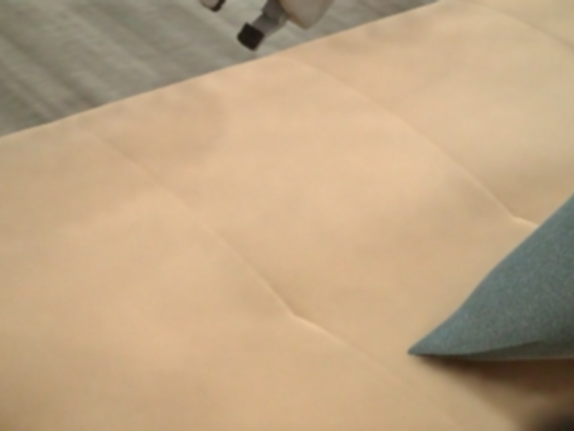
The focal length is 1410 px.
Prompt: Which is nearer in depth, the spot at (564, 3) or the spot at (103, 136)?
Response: spot at (103, 136)

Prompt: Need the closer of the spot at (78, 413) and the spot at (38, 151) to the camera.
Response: spot at (78, 413)

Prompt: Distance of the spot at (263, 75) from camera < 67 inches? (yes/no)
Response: Yes.

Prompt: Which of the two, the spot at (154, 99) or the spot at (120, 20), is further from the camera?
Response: spot at (120, 20)

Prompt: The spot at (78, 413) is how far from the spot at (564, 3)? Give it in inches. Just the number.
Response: 24.8

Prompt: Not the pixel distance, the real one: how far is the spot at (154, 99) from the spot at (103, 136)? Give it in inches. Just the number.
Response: 2.9

